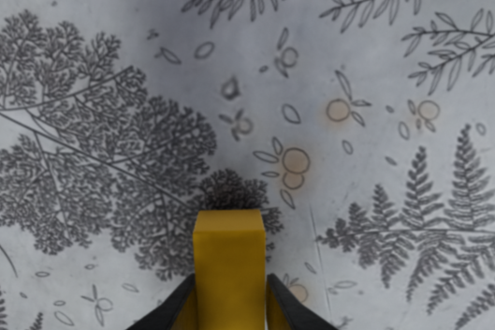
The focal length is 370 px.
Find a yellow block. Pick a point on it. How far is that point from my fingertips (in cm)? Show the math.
Where the fingertips would meet: pixel (230, 269), depth: about 14.3 cm
Yellow block: pixel (218, 272), depth: about 13.2 cm
Ahead = object depth - fingertip depth = 13.2 - 14.3 = -1.1 cm
Right of the fingertips: about -0.4 cm
Down from the fingertips: about 0.0 cm
Total distance = sqrt(ahead^2 + right^2 + down^2) = sqrt((-1.1)^2 + (-0.4)^2 + 0.0^2) = 1.2 cm
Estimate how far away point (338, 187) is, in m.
0.15
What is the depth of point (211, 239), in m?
0.13
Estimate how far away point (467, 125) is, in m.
0.14
